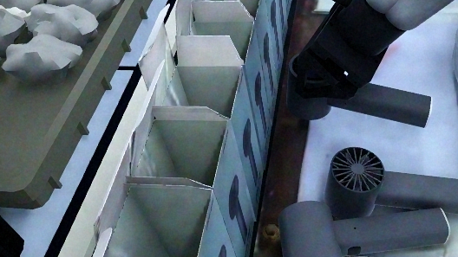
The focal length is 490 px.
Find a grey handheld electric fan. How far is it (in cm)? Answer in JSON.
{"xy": [315, 243], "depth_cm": 44.7}
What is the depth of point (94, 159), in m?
0.618
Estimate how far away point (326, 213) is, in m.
0.479
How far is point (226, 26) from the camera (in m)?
0.526
